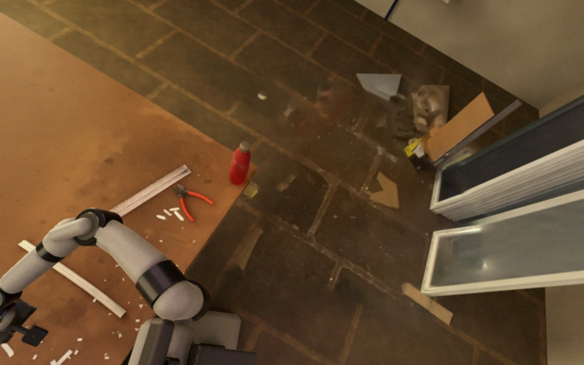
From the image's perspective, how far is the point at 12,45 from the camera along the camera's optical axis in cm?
136.2

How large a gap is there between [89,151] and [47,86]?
38.9 cm

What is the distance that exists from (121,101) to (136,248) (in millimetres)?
1004

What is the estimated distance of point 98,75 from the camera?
141.6 centimetres

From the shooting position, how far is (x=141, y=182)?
4.034 ft

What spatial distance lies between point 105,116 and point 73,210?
448 millimetres

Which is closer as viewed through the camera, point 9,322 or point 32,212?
point 9,322

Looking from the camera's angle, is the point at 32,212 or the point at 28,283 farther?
the point at 32,212

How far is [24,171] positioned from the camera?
3.690ft

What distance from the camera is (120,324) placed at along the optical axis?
0.987 m

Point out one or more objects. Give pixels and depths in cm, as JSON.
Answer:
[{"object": "red bottle", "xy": [240, 170], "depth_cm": 122.2}, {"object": "white plastic molding strip", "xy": [133, 205], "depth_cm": 117.6}, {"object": "red handled pliers", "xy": [182, 192], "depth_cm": 124.7}]

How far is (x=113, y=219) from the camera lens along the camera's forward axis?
71.1 centimetres

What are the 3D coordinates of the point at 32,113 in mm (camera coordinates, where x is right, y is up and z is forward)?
(-1072, 284, 1239)

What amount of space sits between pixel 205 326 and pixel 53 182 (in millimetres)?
973

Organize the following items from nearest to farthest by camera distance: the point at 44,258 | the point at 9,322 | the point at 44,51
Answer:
the point at 44,258
the point at 9,322
the point at 44,51

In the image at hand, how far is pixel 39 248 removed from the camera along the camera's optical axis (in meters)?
0.692

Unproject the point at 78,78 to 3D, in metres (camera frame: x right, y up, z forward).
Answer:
(-0.981, 0.478, 1.378)

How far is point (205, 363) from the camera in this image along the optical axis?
62.7 cm
